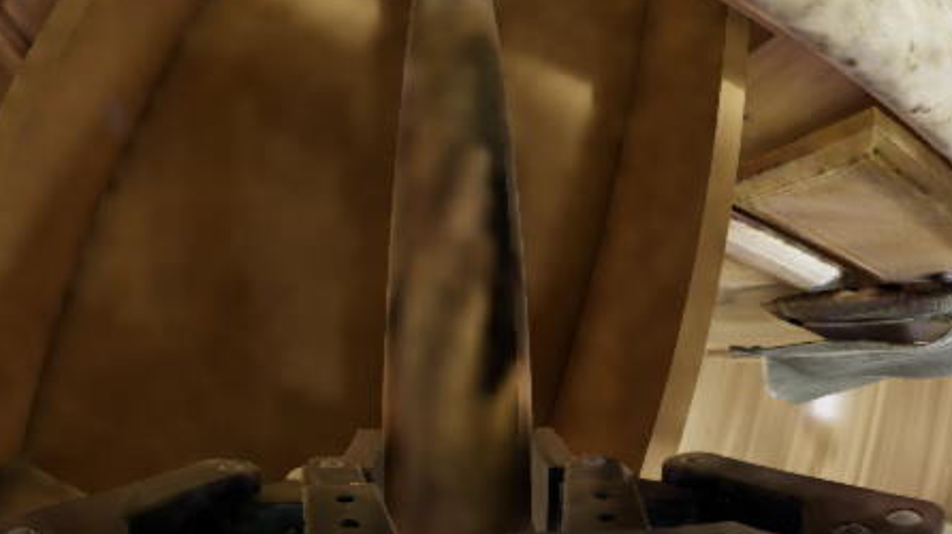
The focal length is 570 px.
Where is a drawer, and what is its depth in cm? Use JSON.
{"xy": [916, 208], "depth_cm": 23.5}
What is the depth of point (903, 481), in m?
1.157
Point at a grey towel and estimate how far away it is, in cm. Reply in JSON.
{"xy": [884, 338], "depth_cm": 36.8}
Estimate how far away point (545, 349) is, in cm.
26.0
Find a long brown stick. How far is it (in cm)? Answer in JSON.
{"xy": [427, 391], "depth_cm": 13.3}
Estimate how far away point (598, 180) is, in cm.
28.3
